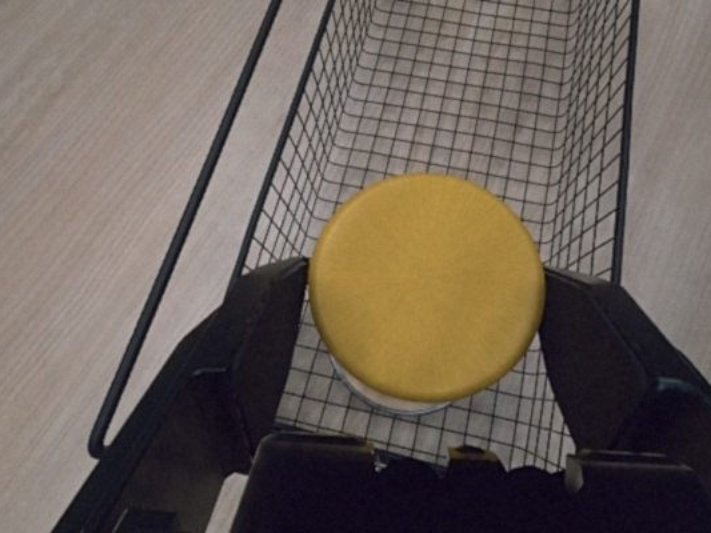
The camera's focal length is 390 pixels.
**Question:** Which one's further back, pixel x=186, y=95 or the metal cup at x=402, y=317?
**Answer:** Seen from the camera, of pixel x=186, y=95 and the metal cup at x=402, y=317 the further one is pixel x=186, y=95.

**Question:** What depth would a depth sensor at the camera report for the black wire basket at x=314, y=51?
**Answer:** Looking through the camera, the black wire basket at x=314, y=51 is about 19.1 cm away.

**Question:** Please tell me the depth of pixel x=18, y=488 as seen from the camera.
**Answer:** Relative to the camera, pixel x=18, y=488 sits at a depth of 21.7 cm.

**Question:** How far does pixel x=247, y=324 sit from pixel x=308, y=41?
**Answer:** The direct distance between pixel x=308, y=41 and pixel x=247, y=324 works out to 27.7 cm.

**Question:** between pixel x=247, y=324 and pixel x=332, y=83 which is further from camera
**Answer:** Between pixel x=247, y=324 and pixel x=332, y=83, the greater distance from the camera belongs to pixel x=332, y=83.

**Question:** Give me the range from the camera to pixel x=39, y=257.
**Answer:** The distance between the lens and pixel x=39, y=257 is 25.5 cm.

